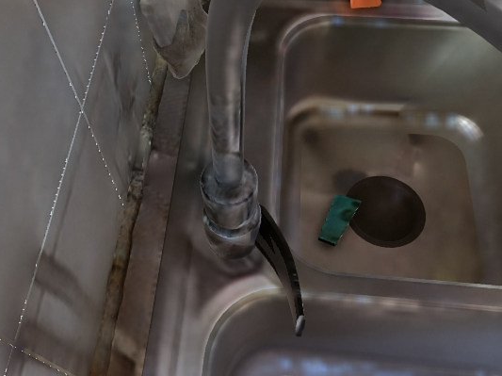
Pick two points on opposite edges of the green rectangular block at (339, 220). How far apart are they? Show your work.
Real span ≈ 2.8 cm
Opposite edges: (327, 215), (348, 224)
Span in pixels = √((348 − 327)² + (224 − 215)²) = 23 px
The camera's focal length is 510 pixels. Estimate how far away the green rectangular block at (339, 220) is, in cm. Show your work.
Depth = focal length × real span ÷ span in pixels = 510 × 2.8 ÷ 23 = 62.1 cm
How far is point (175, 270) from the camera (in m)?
0.434
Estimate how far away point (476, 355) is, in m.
0.519
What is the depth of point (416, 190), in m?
0.656
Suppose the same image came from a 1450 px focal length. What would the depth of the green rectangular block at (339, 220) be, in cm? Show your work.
Depth = focal length × real span ÷ span in pixels = 1450 × 2.8 ÷ 23 = 176.5 cm
